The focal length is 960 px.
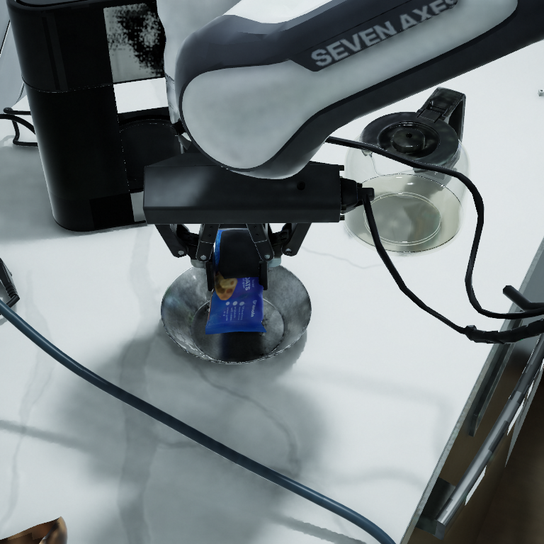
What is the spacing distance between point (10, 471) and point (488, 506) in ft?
3.361

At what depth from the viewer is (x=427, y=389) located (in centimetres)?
82.6

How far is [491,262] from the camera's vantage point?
93.6 cm

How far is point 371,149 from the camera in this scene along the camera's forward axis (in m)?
0.720

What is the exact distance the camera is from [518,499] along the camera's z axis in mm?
1789

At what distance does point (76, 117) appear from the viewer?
0.885 m

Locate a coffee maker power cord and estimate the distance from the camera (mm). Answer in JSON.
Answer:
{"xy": [5, 281], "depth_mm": 913}

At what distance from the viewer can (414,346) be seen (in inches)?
33.92

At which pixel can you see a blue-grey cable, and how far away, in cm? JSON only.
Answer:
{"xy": [271, 473], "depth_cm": 72.3}

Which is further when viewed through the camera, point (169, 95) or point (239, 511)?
point (239, 511)

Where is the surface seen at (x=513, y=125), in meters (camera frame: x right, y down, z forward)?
(0.277, -0.168, 1.096)

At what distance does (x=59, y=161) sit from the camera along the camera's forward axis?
0.920m

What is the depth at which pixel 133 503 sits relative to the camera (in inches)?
29.69

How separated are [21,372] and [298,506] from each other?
282 millimetres

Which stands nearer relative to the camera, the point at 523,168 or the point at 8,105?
the point at 523,168

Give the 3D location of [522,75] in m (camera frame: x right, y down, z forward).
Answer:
(0.305, -0.239, 1.168)

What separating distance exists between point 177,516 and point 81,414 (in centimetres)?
13.5

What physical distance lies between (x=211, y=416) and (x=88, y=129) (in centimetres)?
29.5

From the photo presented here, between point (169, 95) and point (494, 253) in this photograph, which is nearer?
point (169, 95)
